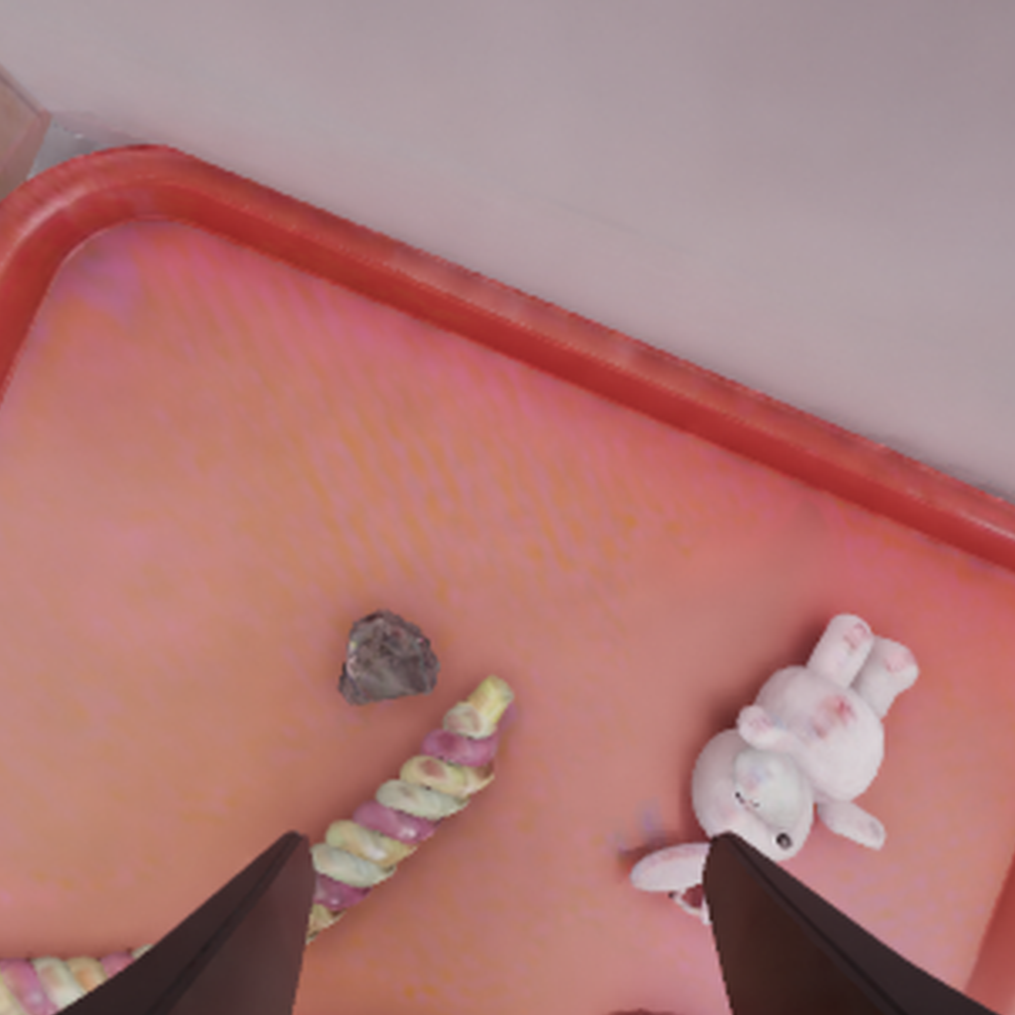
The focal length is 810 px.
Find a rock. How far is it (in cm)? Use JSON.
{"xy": [388, 653], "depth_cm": 23.6}
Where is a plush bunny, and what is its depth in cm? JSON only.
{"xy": [741, 781], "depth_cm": 24.0}
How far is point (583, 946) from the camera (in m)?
0.27
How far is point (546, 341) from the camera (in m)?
0.26
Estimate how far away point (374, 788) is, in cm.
26.4
